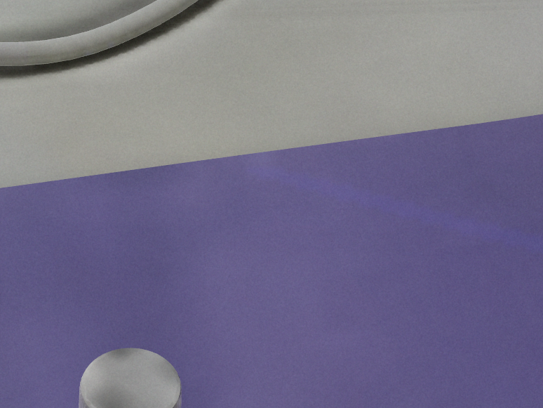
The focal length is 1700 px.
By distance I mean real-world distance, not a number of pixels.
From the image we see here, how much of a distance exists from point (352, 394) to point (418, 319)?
0.113 ft

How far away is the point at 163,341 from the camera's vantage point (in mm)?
461

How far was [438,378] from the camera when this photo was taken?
18.09 inches

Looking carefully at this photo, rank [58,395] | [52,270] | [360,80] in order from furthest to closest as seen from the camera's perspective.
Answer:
[360,80] → [52,270] → [58,395]

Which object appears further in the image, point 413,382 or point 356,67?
point 356,67

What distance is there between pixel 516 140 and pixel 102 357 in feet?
0.714

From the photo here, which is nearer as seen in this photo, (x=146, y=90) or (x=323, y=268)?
(x=323, y=268)

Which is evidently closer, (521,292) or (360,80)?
(521,292)

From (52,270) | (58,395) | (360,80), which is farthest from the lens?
(360,80)

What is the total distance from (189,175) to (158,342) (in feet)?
0.218

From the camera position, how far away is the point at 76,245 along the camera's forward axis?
0.484 meters

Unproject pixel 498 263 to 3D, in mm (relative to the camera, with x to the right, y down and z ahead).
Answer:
(66, 17, 493)

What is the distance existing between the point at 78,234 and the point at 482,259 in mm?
117

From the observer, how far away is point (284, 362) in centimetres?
45.9

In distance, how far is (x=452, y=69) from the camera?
1.830 ft

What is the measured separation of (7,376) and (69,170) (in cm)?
8.3

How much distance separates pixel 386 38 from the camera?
22.31 inches

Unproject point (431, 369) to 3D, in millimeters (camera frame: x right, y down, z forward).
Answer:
(44, 45, 462)

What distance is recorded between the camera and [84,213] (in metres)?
0.493

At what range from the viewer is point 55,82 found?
53.7 centimetres

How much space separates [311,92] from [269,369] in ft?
0.391

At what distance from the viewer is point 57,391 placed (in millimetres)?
445

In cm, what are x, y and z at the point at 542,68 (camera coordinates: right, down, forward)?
(9.0, -4.5, 56.2)
